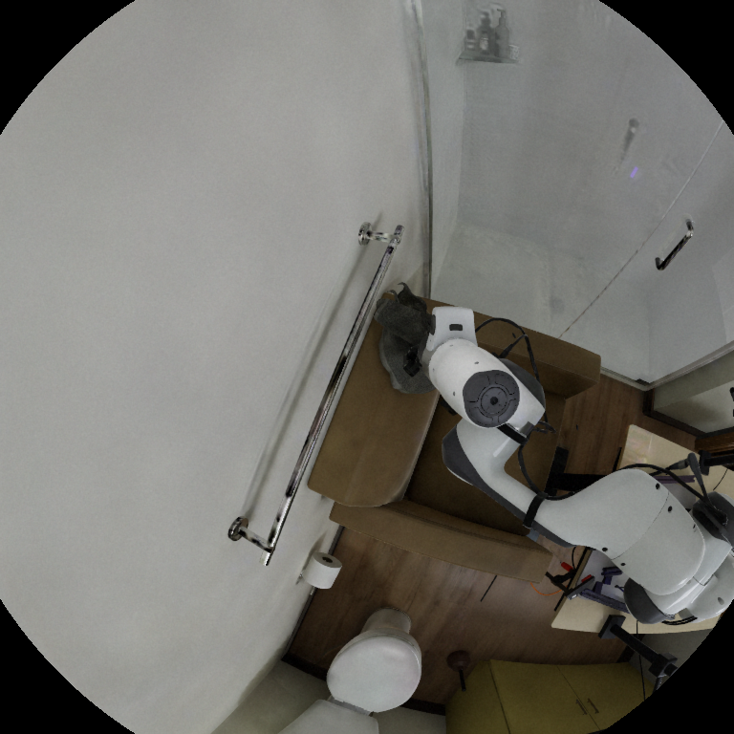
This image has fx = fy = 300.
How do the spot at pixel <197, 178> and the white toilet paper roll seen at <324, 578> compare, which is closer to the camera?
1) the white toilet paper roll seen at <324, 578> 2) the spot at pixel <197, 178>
2
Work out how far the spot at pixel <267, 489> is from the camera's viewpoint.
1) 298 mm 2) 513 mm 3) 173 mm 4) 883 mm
2
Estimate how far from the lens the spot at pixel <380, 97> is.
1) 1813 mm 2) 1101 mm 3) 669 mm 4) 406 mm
4
